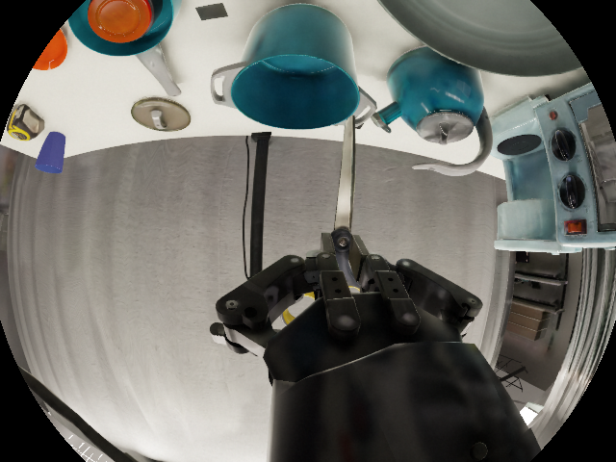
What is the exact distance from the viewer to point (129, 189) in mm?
713

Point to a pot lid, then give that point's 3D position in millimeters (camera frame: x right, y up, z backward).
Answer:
(160, 114), at (-236, 187, -263)

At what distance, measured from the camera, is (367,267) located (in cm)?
12.7

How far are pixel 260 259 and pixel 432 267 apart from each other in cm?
71.3

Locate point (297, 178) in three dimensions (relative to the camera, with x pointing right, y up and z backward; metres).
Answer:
(-0.036, 0.189, -0.778)

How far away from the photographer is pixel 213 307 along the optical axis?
727 mm

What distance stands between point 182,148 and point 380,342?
92.6cm

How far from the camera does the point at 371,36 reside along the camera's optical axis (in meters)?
0.151

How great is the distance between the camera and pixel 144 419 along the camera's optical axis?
2.081ft

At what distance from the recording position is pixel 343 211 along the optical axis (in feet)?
0.545

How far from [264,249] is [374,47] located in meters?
0.682

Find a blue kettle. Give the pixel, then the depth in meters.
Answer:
(422, 89), 0.164 meters

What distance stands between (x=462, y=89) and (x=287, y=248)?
68.9 centimetres

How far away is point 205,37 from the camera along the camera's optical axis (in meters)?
0.146

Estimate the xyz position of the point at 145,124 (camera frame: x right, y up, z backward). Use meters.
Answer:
(-0.289, 0.189, -0.286)

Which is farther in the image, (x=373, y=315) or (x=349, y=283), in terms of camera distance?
(x=349, y=283)

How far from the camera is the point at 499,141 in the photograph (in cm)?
22.9

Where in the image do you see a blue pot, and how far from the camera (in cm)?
(269, 77), 20.9 cm

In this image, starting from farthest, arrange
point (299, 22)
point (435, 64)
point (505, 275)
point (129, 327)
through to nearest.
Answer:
point (505, 275)
point (129, 327)
point (435, 64)
point (299, 22)

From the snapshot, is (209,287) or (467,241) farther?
(467,241)
